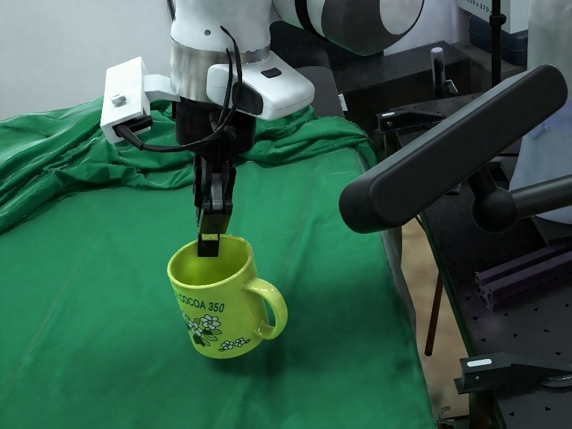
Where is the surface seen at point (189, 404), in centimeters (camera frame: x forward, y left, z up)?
(71.3, 9.6, -19.0)

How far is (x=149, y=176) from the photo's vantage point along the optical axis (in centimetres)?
113.3

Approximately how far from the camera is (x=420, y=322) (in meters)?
1.817

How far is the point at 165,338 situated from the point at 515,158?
47.0cm

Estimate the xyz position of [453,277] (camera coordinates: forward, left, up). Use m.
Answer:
(0.765, -0.180, -0.068)

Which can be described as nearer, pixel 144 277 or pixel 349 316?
pixel 349 316

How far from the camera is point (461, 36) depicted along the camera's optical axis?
2.346 meters

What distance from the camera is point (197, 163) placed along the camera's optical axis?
27.43 inches

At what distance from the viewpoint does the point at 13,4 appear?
1.986 metres

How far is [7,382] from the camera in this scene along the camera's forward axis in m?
0.788

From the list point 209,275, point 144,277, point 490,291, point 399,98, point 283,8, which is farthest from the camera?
point 399,98

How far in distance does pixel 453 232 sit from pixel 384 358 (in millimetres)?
192

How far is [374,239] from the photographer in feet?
2.940

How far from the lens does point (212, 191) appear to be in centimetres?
65.3

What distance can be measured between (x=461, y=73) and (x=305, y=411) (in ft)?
5.262

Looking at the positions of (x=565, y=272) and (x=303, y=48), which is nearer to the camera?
(x=565, y=272)

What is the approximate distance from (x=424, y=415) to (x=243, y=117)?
31.8cm
